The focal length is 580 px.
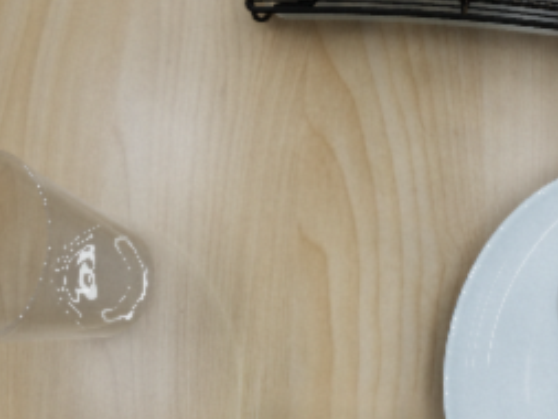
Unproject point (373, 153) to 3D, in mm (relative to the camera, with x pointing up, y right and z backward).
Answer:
(27, 44, -269)

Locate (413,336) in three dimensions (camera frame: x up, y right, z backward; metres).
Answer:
(-0.056, 0.060, -0.250)

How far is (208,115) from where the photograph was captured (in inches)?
11.10

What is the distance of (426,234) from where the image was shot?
10.19 inches

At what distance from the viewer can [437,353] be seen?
24.7 centimetres

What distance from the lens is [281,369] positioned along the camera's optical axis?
0.253 m

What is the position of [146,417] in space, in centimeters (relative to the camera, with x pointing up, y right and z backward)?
(-9.5, -6.3, -25.5)

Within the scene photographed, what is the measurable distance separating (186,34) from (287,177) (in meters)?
0.096

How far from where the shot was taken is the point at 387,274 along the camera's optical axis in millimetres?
257

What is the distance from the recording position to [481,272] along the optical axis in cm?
23.6

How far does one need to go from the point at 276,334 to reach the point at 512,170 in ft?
0.441

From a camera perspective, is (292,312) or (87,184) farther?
(87,184)

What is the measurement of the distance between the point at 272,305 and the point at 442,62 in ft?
0.473

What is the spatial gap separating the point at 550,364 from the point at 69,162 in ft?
0.827

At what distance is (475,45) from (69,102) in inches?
8.30

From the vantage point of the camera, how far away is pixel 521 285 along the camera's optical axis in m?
0.242

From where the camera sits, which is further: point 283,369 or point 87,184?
point 87,184

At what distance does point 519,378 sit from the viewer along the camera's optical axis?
23.5 centimetres

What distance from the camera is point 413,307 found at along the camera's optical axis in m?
0.253

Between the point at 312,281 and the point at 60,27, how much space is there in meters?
0.198

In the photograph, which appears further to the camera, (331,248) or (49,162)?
(49,162)
